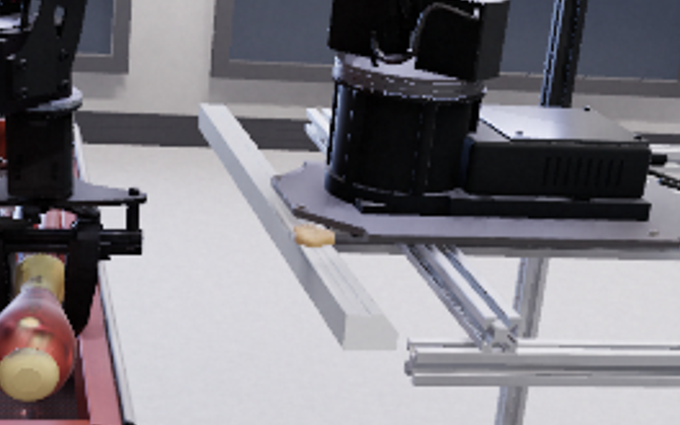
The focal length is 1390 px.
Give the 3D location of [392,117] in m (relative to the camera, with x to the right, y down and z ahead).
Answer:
(0.031, -0.057, 0.835)

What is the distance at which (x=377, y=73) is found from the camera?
827 mm

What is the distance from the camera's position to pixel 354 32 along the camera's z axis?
0.869m

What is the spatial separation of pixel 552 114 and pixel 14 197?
42.4cm

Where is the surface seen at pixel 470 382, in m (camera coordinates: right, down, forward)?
(0.069, 0.090, 0.740)

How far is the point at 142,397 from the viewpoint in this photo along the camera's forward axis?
8.236 ft

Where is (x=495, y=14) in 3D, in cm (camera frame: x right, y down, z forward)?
(9.0, -11.5, 82.6)

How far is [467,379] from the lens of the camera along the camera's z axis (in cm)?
73.9

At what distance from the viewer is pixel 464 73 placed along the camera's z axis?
828 millimetres

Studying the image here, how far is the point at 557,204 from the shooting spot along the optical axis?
2.857 feet

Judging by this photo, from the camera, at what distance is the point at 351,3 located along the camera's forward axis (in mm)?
866

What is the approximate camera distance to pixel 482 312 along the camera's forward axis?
0.736 m

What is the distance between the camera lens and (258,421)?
2472mm
